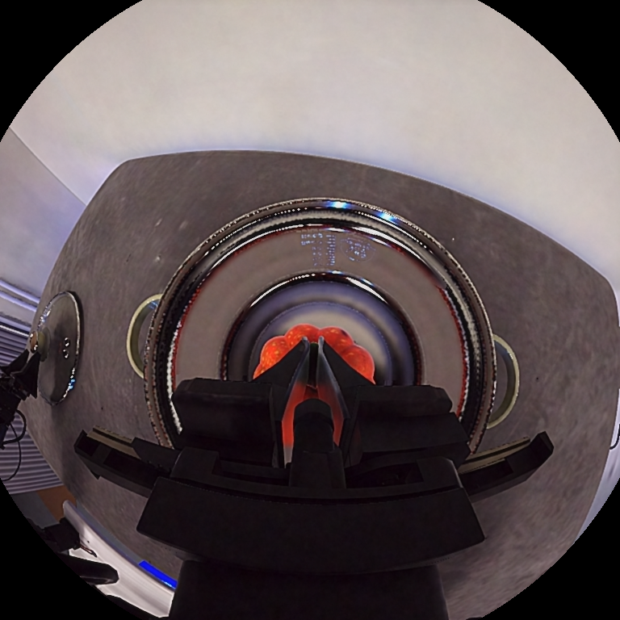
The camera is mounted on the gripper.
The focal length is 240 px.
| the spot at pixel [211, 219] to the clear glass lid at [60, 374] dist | 397 mm. |
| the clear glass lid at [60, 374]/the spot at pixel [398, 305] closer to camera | The spot at pixel [398, 305]. |
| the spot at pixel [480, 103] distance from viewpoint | 172 mm. |
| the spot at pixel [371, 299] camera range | 232 mm. |
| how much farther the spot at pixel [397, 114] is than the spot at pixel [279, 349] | 105 mm. |
